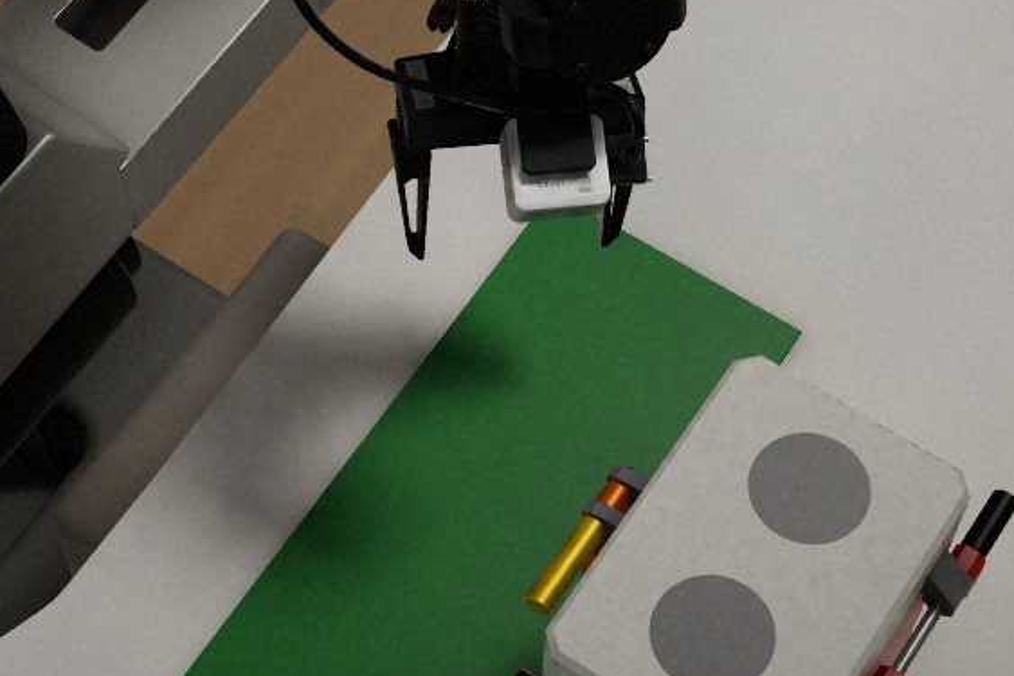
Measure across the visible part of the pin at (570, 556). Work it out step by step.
Physical span: about 4.6 cm
Edges: (533, 610), (597, 520)
Span in the image = sqrt((597 - 533)^2 + (610 - 520)^2) = 110 px
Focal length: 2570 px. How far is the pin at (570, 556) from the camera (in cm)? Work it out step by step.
Depth = focal length * physical span / span in the image = 2570 * 4.6 / 110 = 107.5 cm
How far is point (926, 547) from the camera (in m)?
1.032
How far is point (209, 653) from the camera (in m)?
1.221
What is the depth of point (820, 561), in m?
1.030
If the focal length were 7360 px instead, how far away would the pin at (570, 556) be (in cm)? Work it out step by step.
Depth = focal length * physical span / span in the image = 7360 * 4.6 / 110 = 307.8 cm
